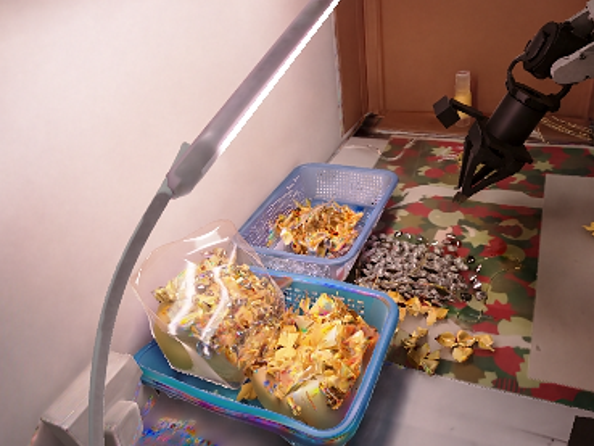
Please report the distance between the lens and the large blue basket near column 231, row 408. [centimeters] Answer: 50.8
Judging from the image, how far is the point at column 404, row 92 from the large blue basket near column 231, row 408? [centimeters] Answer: 89.8
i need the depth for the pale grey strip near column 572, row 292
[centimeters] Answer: 66.8
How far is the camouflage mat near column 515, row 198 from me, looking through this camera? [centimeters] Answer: 86.5
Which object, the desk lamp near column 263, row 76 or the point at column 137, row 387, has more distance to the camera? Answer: point at column 137, row 387
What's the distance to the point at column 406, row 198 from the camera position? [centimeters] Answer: 91.1
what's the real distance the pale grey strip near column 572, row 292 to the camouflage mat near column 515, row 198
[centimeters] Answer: 23.9
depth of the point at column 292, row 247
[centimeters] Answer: 83.0
